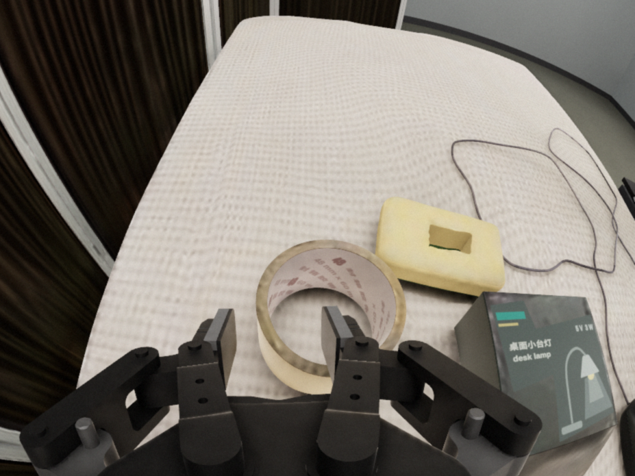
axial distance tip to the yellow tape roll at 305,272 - 8 cm
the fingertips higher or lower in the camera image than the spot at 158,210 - lower
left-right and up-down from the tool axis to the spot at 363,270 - right by 6 cm and up by 1 cm
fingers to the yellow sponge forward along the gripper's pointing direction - 8 cm
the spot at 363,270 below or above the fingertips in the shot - above
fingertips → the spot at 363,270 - 9 cm
